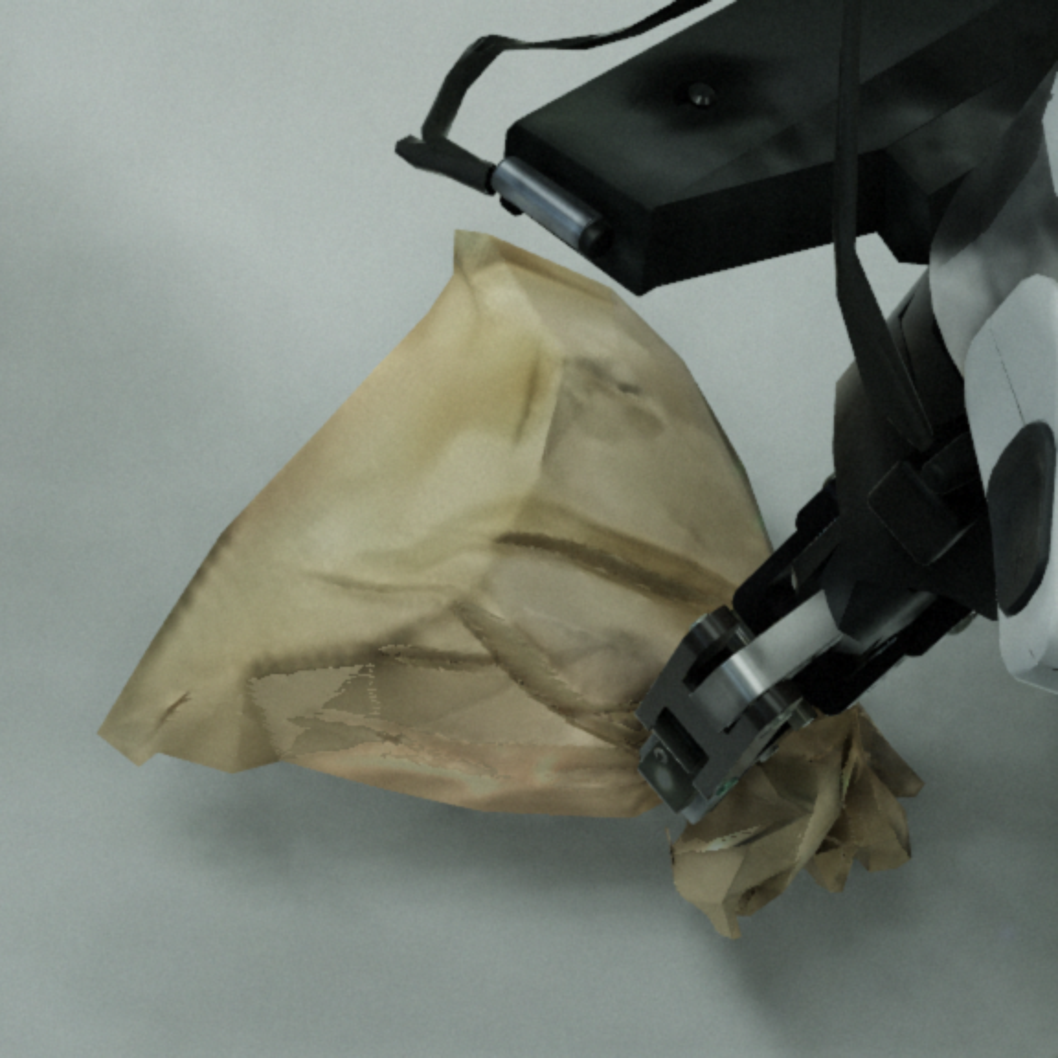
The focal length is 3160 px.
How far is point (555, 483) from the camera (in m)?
0.71
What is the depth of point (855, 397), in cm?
62.4
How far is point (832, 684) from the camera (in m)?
0.67
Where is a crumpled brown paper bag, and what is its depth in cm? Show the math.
Position in the image: (416, 579)
Edge pixels: (366, 784), (656, 332)
Apparent size = sqrt((656 - 366)^2 + (784 - 332)^2) = 537 px
Actual size ≈ 12.9 cm
Depth = focal length * actual size / apparent size = 3160 * 12.9 / 537 = 75.9 cm
